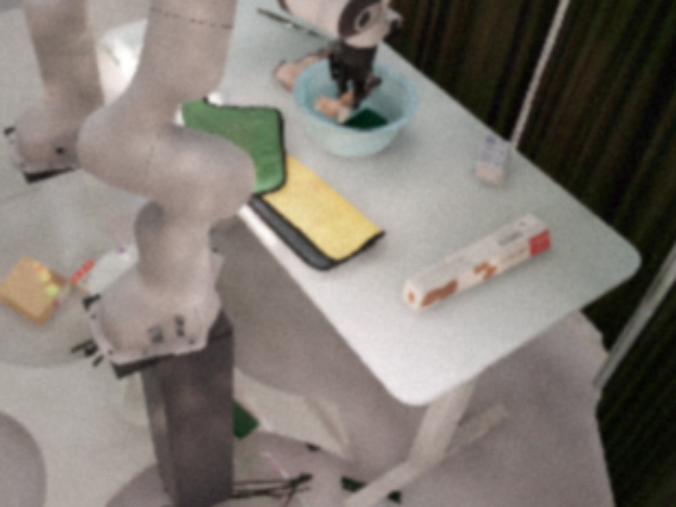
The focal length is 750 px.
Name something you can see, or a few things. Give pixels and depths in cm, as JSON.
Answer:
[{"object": "long white box", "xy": [469, 269], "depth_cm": 133.5}]

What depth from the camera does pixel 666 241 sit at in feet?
5.842

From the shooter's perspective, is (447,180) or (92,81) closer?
(92,81)

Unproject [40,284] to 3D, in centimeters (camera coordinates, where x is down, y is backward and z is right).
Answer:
(9.0, -208.8, -85.9)

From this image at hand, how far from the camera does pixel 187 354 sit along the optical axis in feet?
4.097

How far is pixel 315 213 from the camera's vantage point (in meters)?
1.417

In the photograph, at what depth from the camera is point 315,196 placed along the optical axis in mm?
1445

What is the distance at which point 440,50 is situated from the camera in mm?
2067

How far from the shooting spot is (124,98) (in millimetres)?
960

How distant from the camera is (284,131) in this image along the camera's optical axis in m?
1.606

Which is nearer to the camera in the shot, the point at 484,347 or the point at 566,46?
the point at 484,347

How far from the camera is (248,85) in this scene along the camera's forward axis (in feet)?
5.572

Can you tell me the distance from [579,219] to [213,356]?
76.0 cm

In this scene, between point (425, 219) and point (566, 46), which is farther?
point (566, 46)

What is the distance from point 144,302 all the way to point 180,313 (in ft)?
0.199

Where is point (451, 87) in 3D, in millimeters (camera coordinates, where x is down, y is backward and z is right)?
(-459, -2133, 312)

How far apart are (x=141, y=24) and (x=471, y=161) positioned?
87.1 cm

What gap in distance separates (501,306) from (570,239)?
23.4 cm
